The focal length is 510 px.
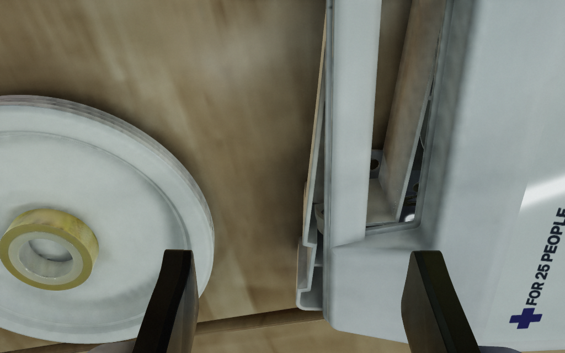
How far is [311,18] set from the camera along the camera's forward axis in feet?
0.703

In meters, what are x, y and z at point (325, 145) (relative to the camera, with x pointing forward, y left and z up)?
(0.198, -0.017, 0.012)

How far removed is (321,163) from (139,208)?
96mm

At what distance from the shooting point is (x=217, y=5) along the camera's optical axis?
0.690 ft

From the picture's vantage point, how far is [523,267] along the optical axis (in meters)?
0.204

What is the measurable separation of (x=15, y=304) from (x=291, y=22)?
21.5 centimetres

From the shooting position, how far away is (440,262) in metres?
0.117

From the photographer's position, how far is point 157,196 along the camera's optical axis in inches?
9.85

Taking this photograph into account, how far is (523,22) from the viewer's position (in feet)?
0.492

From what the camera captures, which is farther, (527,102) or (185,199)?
(185,199)

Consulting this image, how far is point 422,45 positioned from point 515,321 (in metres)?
0.127

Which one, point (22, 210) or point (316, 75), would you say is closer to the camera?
point (316, 75)

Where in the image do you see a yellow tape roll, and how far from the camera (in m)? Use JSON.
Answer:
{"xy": [38, 222], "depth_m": 0.243}

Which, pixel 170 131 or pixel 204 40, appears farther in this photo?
pixel 170 131

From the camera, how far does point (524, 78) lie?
159mm

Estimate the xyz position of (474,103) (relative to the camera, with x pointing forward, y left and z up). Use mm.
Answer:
(167, -64, 24)

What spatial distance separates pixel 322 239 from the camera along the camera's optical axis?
0.836ft

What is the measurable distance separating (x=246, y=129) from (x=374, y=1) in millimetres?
99
